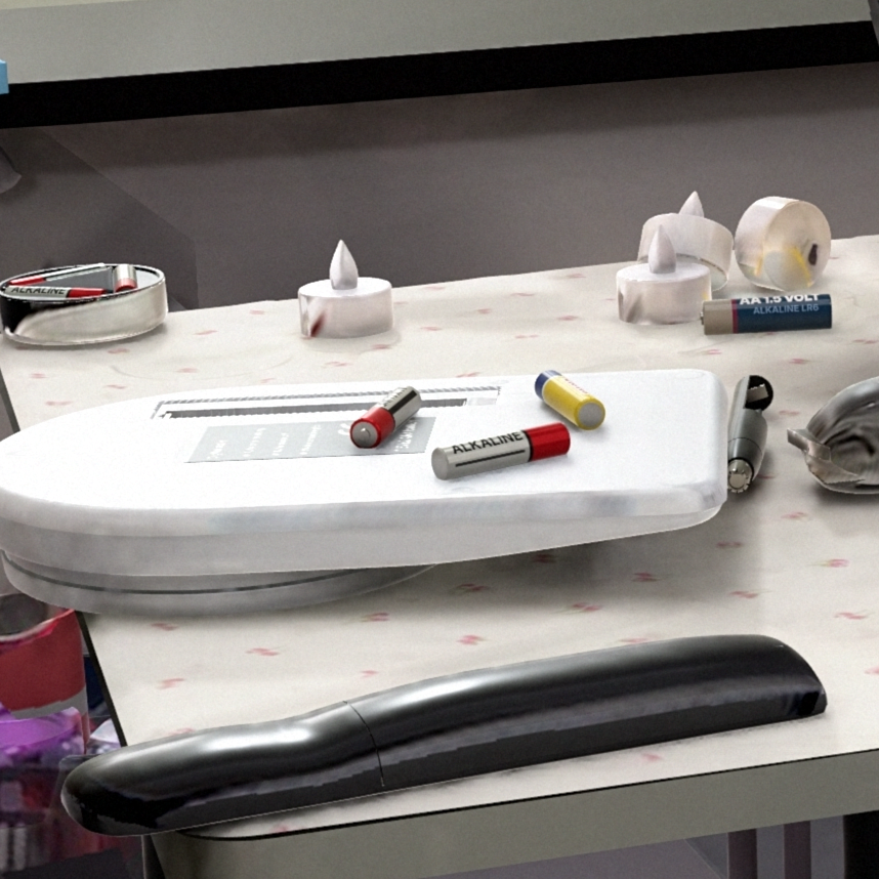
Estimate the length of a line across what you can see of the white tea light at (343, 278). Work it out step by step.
True size ≈ 3.9 cm
Endpoints: (341, 240), (348, 338)
Apparent size = sqrt((348 - 341)^2 + (338 - 240)^2) = 98 px
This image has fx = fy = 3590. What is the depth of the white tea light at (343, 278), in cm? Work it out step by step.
Depth = focal length * true size / apparent size = 3590 * 3.9 / 98 = 142.9 cm
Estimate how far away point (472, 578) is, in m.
1.074
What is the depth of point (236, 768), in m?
0.887
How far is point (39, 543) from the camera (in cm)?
105.5
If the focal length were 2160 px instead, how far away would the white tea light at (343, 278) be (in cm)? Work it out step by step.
Depth = focal length * true size / apparent size = 2160 * 3.9 / 98 = 86.0 cm
